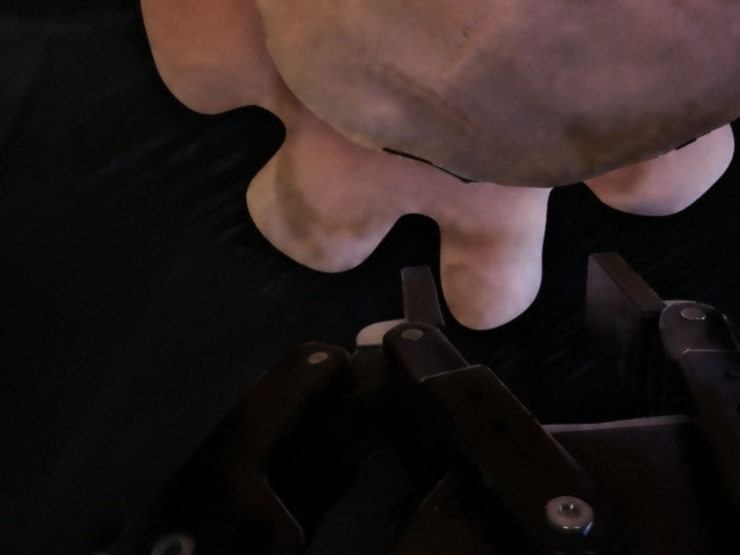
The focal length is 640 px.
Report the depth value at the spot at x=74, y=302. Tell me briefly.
0.208m from the camera.
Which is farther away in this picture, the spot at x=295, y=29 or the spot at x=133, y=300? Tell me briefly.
Farther: the spot at x=133, y=300
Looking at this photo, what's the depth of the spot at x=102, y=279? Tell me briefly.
About 0.206m from the camera.
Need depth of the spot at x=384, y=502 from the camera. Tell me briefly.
0.222m or so.
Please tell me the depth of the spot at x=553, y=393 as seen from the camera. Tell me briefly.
Looks like 0.212m.
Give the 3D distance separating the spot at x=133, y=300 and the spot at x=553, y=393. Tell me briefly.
Best guess: 0.140m.
